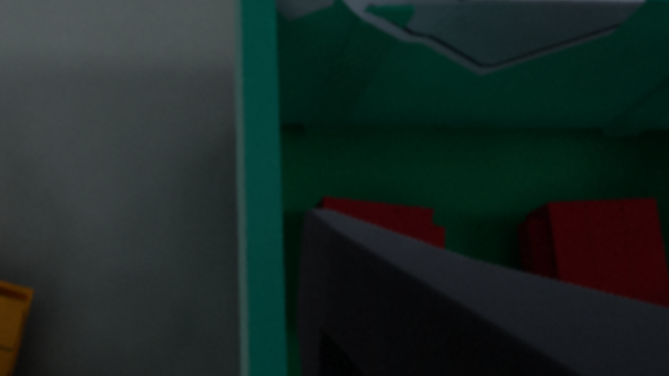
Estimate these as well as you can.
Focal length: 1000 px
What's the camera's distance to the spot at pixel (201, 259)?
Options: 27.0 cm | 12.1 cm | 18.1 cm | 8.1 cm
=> 27.0 cm
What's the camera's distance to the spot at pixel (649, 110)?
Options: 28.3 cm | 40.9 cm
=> 28.3 cm
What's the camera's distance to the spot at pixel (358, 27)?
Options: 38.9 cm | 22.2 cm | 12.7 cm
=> 22.2 cm
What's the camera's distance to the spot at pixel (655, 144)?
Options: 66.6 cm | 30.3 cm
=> 30.3 cm
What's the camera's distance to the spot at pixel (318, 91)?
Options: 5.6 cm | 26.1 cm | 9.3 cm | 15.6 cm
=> 26.1 cm
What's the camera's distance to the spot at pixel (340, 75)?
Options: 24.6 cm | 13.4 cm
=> 24.6 cm
